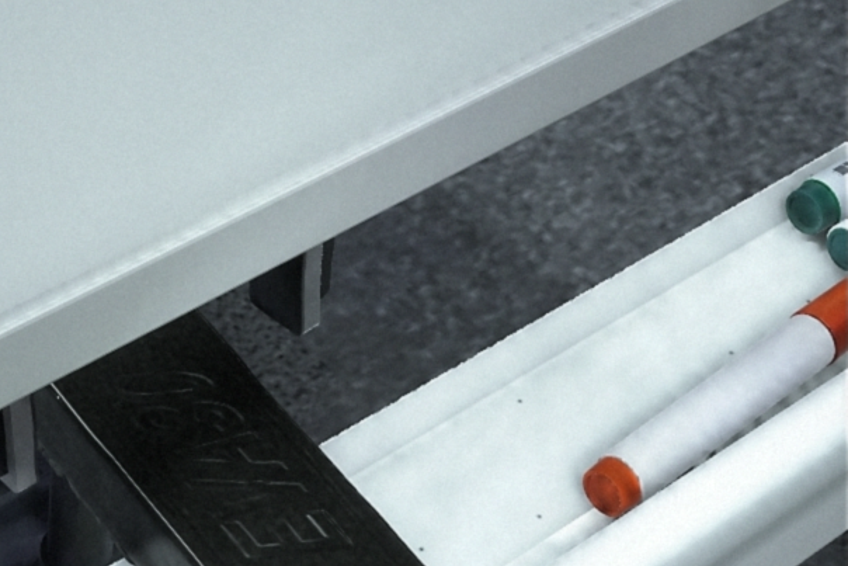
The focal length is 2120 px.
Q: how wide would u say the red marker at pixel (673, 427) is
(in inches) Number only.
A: 0.7
